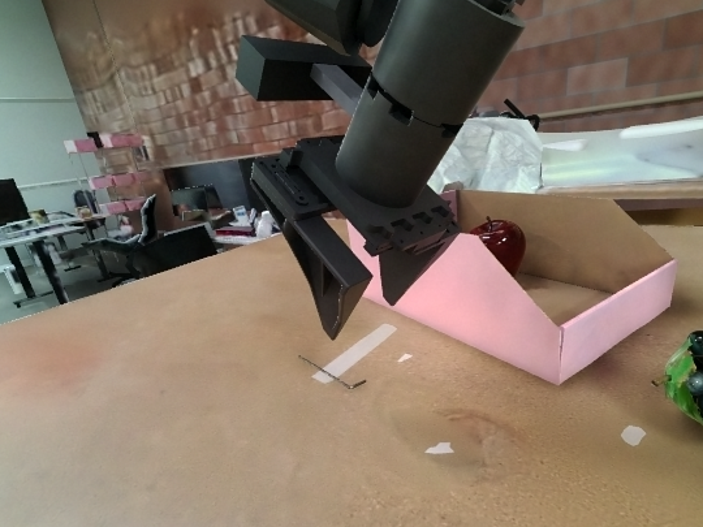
| depth at point [557, 298] | 44.5 centimeters. |
| point [102, 302] camera distance | 68.0 centimeters. |
| viewer distance to point [229, 401] | 34.3 centimeters. |
| point [557, 298]–point [587, 221] distance | 9.8 centimeters. |
| depth at point [587, 221] | 44.7 centimeters. |
